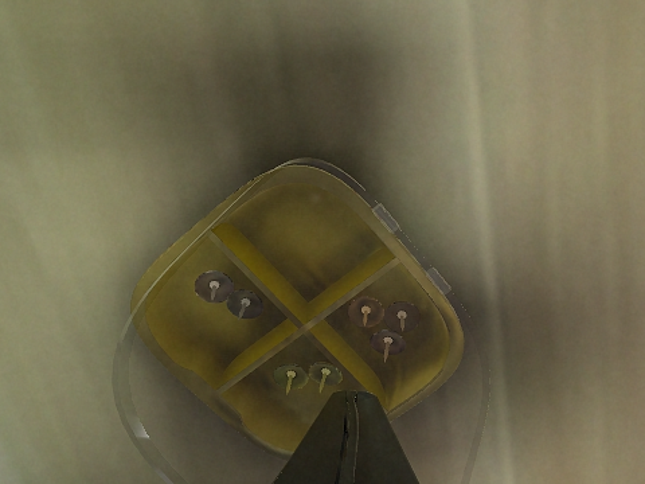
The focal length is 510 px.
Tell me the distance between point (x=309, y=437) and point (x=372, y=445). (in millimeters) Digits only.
8
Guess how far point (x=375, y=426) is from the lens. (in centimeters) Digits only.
6.8
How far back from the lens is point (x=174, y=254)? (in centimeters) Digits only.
12.8
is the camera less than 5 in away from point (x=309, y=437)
yep
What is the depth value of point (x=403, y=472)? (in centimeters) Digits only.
5.6
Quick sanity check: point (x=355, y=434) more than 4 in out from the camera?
nope
